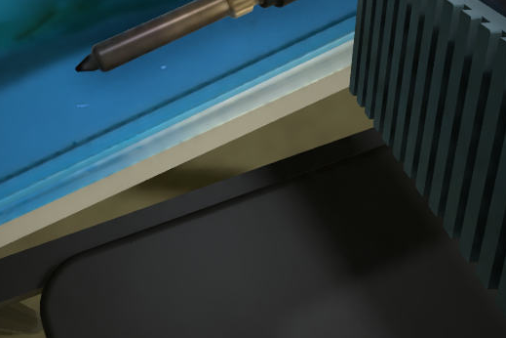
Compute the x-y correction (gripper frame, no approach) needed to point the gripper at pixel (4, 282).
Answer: Left: 4.0in; down: 11.2in.
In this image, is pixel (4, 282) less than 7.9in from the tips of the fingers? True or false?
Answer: False.
